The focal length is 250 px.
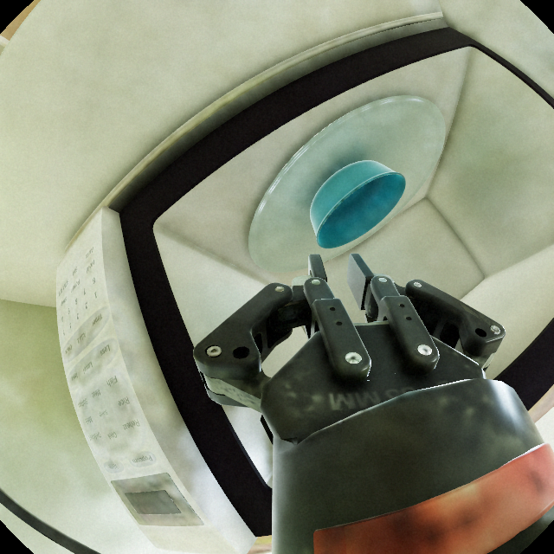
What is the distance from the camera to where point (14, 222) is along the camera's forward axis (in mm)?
141

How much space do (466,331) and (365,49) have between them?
23.8 cm

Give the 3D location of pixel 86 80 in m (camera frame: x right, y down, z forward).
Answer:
(-0.129, -0.134, 0.100)

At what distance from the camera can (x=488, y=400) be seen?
3.2cm

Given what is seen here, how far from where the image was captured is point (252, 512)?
0.109m

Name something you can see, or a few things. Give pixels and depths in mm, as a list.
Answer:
- blue bowl [363,182]: 194 mm

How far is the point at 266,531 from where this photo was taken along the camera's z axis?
0.337 feet

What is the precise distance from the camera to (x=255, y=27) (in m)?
0.125

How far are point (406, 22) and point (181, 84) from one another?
8.84 inches

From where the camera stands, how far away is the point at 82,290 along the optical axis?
154 mm

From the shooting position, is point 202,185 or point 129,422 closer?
point 129,422

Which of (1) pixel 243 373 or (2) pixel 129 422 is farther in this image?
(2) pixel 129 422

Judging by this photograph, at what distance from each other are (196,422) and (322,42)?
312 mm

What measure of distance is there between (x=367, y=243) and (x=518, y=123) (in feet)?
1.145

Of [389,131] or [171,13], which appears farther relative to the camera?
[389,131]

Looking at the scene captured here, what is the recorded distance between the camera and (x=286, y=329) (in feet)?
0.411

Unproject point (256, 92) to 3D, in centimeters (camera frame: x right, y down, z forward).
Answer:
(-1.6, -14.6, 16.4)

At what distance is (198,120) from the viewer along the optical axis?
0.552 ft
